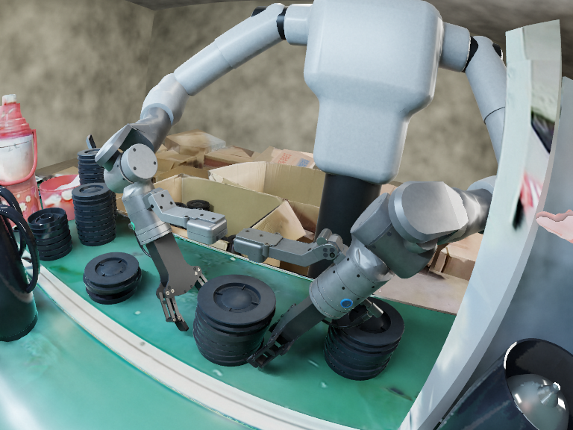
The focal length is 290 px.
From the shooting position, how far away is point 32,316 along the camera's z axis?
0.342 m

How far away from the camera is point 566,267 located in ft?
0.539

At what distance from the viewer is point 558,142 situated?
144 mm

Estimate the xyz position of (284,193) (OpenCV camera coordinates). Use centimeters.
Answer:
(-1.2, -13.7, 185.7)

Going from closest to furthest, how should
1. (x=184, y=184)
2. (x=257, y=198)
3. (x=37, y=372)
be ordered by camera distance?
(x=37, y=372) < (x=257, y=198) < (x=184, y=184)

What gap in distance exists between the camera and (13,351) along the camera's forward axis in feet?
0.920

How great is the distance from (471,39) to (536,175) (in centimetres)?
45.1

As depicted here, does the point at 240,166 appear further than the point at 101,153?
Yes

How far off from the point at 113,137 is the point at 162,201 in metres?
0.127

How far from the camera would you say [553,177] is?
0.153 m

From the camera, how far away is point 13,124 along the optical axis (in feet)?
1.711

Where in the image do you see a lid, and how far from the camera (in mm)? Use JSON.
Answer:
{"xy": [124, 274], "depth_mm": 458}

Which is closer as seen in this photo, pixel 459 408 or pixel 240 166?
pixel 459 408

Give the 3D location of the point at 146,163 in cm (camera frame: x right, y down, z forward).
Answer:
(-20.8, -7.7, 39.0)

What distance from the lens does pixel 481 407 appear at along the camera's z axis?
0.140 meters

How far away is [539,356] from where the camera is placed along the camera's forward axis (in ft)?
0.544

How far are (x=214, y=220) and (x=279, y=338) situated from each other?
17.8cm

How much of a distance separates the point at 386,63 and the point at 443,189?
0.983ft
